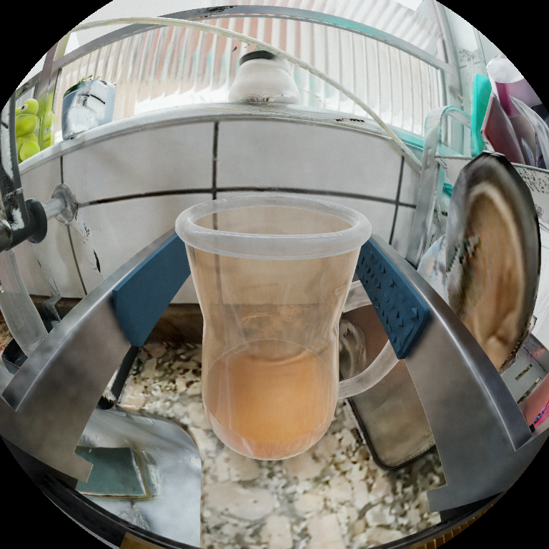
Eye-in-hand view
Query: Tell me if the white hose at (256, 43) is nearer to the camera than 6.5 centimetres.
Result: no
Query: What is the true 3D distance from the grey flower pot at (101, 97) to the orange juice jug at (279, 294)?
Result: 29.4 centimetres
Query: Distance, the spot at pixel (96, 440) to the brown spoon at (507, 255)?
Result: 44.9 centimetres
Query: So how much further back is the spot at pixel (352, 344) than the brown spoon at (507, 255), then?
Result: 15.7 centimetres
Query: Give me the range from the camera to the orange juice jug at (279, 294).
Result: 6.5 centimetres
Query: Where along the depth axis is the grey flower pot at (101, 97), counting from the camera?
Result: 13.3 centimetres
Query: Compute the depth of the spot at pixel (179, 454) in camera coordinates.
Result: 20.3 centimetres
